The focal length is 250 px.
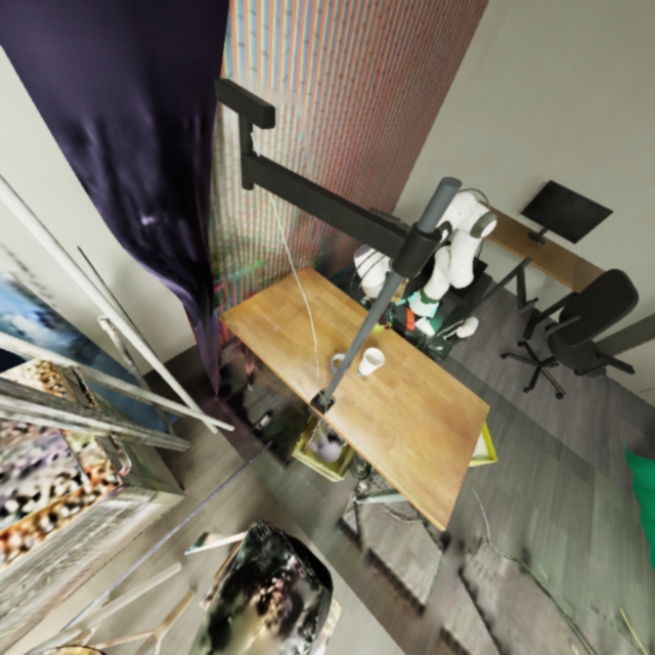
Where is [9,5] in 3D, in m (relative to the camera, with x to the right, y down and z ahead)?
(-0.563, -0.570, 0.442)

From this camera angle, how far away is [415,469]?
0.940 meters

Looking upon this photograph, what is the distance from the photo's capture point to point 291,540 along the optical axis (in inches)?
30.00

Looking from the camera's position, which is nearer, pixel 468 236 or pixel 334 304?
pixel 468 236

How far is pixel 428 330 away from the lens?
4.656 feet

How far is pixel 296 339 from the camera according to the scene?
3.791 ft

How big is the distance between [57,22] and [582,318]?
297.0 centimetres

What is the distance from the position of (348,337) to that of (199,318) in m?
0.699

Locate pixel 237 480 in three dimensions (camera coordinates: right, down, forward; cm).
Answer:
(-53.9, 92.0, 149.9)

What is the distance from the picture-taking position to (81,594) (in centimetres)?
113.1

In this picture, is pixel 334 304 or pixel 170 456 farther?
pixel 170 456

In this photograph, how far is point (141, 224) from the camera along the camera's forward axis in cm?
82.6

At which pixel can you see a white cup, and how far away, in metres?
(370, 357), 1.122 metres

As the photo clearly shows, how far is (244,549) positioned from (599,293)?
8.966 feet

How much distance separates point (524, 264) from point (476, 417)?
2.703 feet

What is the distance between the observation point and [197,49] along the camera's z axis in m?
0.679

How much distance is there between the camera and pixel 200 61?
701mm

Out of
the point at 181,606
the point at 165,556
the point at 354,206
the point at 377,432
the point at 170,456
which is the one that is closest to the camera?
the point at 354,206
